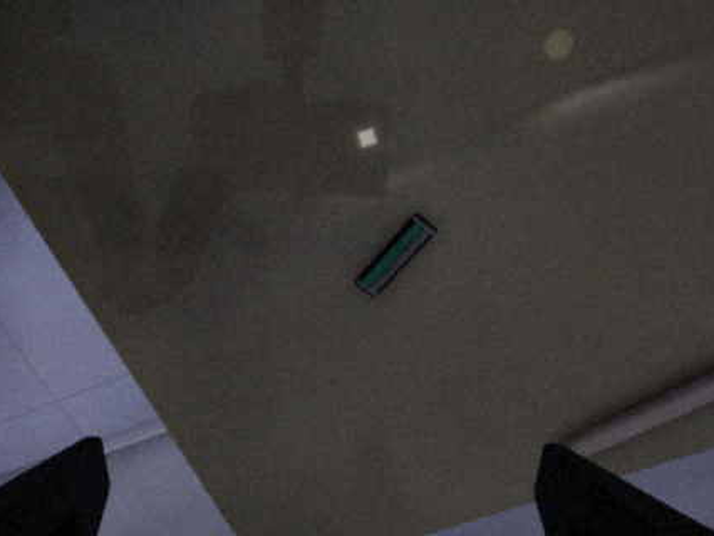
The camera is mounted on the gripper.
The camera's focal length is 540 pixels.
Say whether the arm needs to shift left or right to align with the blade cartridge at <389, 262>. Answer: That's right.
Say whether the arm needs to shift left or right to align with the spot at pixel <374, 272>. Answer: That's right.
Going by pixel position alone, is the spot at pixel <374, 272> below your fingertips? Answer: No.
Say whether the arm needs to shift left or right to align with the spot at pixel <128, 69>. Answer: That's left.
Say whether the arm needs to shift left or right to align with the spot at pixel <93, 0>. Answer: That's left.
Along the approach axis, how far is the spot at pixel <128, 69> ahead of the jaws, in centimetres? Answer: 11.8 centimetres or so.
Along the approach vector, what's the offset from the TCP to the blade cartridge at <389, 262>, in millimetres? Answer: 119 millimetres in the pointing direction.
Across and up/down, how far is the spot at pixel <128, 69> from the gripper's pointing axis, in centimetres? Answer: Go 7.0 centimetres to the left and 7.1 centimetres up.
